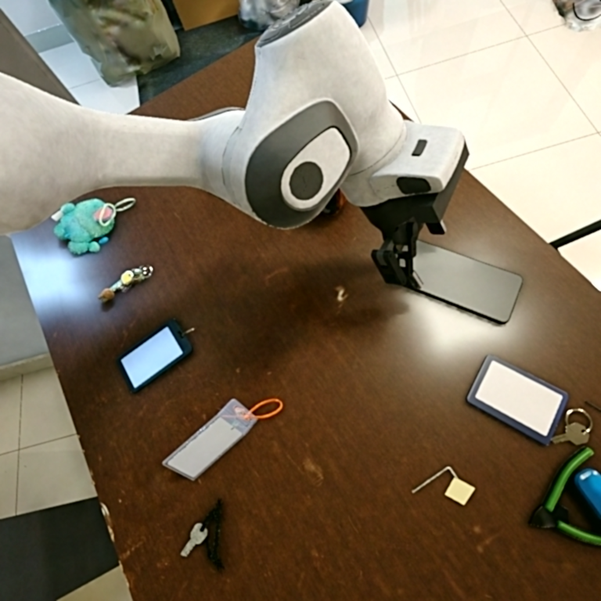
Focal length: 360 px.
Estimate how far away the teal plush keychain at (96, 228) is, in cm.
61.2
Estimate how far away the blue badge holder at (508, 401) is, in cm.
48.4
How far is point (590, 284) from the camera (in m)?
0.51
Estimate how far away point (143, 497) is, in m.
0.49
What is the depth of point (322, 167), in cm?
30.1
